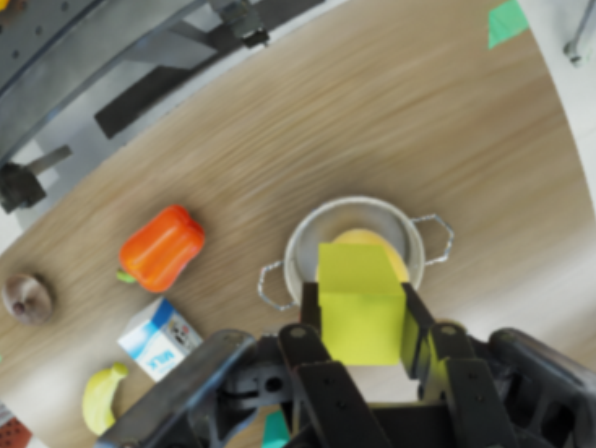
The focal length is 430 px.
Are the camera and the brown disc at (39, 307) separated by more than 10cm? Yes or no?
yes
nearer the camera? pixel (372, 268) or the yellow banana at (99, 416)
pixel (372, 268)
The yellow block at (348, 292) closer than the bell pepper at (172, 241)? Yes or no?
yes
